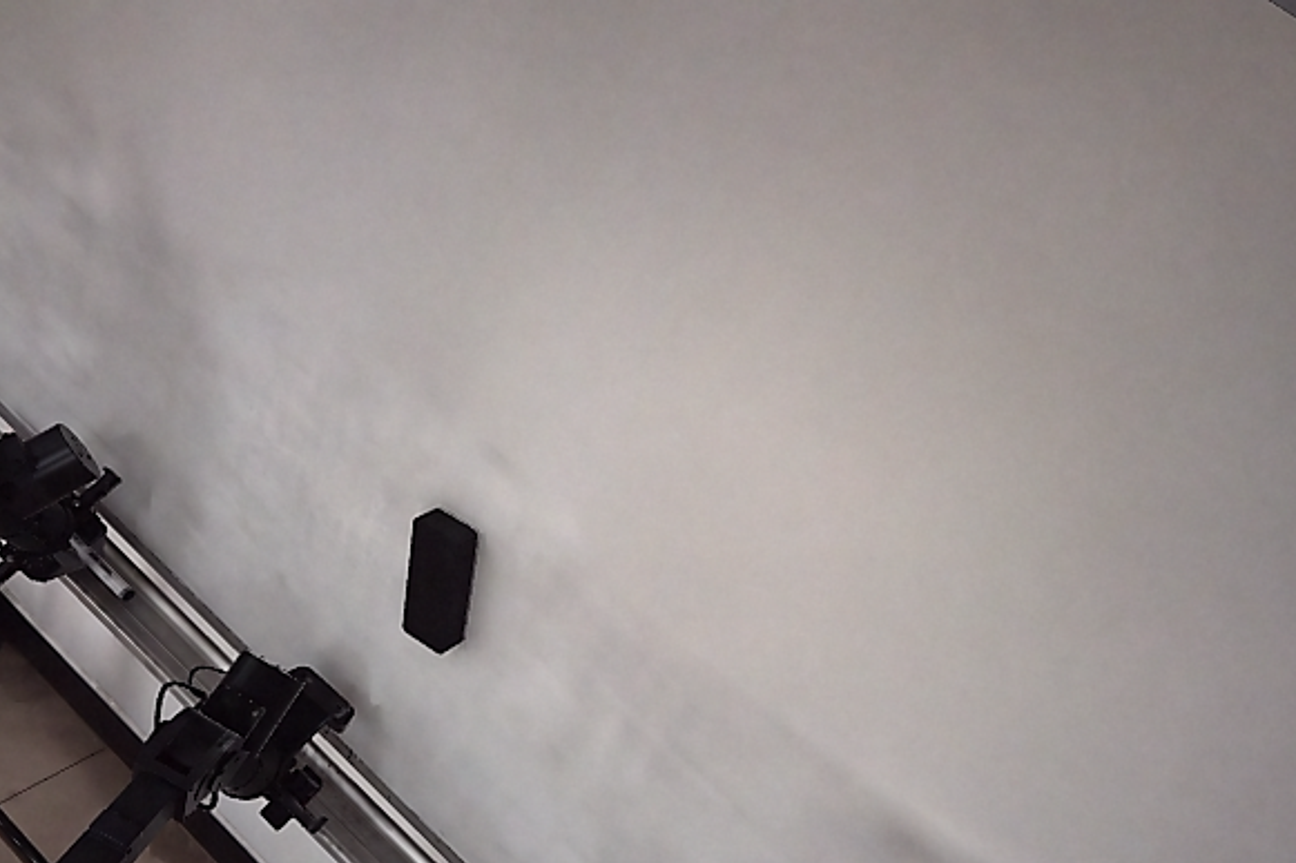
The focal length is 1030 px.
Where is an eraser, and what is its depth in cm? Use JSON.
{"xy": [431, 618], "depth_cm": 89.2}
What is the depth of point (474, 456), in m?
0.84
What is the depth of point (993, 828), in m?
0.71
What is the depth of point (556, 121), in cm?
68.2
